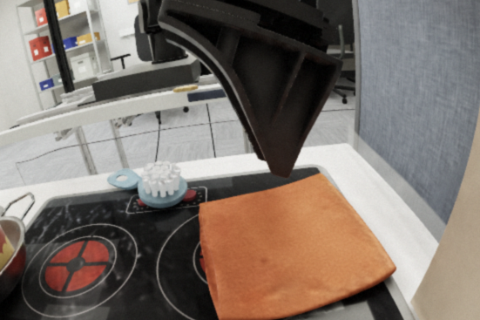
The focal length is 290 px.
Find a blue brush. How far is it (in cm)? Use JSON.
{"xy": [166, 191], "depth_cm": 23.0}
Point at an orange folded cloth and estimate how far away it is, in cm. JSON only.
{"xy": [254, 241], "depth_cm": 16.9}
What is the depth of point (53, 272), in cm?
17.7
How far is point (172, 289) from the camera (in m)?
0.154
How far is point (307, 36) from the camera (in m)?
0.150
